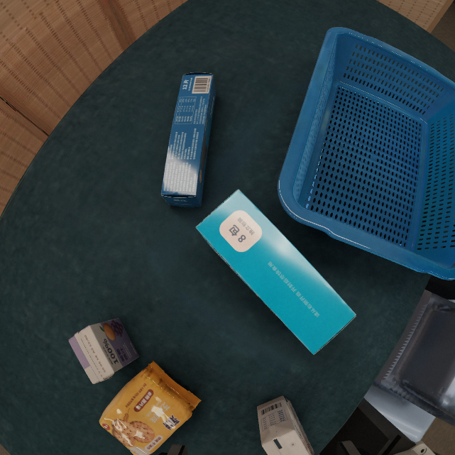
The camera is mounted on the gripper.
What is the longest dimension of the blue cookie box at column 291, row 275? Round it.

16 cm

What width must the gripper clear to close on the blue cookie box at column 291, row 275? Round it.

5 cm

